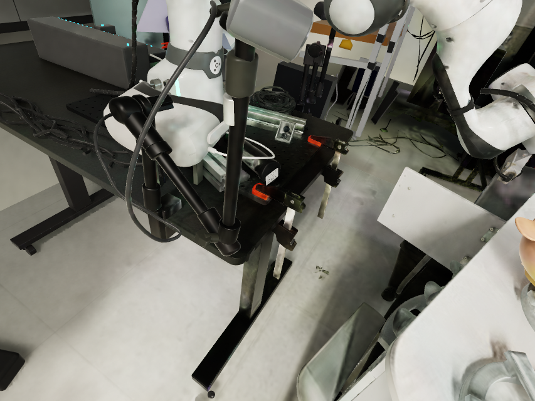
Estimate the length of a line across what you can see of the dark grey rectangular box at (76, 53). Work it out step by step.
Real size ≈ 14.1 cm
Opposite edges: (71, 69), (87, 26)
Size in pixels = √((87 - 71)² + (69 - 26)²) = 46 px
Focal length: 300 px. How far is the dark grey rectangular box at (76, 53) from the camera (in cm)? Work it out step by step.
Distance = focal length × real size / size in pixels = 300 × 14.1 / 46 = 92.0 cm
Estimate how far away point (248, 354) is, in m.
1.106
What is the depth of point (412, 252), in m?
1.224
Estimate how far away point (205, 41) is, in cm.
61.0
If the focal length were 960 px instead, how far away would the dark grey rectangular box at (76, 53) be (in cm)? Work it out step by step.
Distance = focal length × real size / size in pixels = 960 × 14.1 / 46 = 294.3 cm
